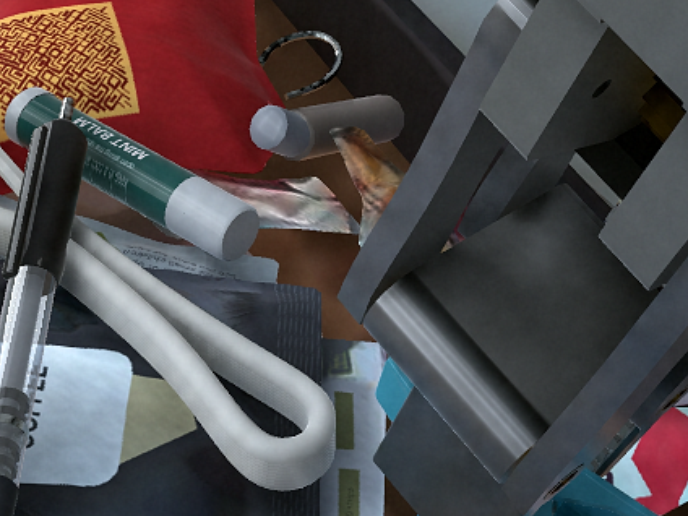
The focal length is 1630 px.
What distance is the green lip balm at (150,185) from the camera at?

about 375 millimetres

Give me the range from the camera to the point at (570,252).

about 190 millimetres

How much distance separates the camera from the point at (401,511)?

about 380 millimetres

